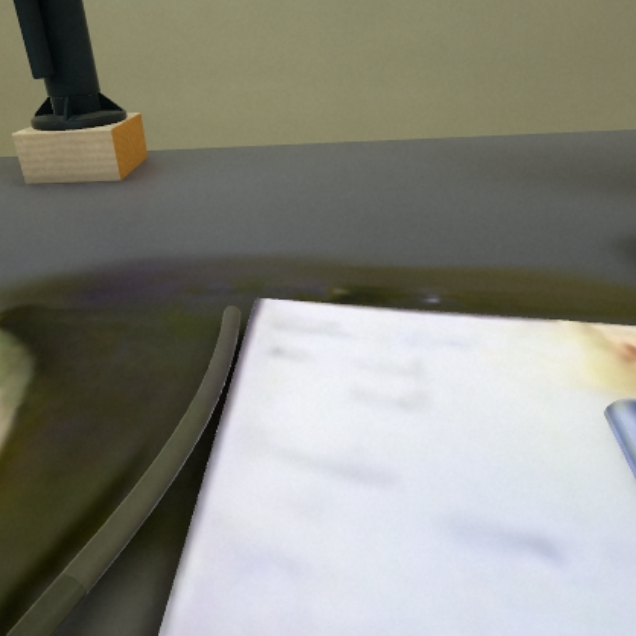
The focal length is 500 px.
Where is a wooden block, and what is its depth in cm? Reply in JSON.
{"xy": [87, 154], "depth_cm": 25.2}
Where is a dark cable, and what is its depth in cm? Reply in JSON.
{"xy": [174, 452], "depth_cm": 8.4}
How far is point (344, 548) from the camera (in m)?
0.062
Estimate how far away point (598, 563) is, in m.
0.060
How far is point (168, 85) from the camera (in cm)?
75.0
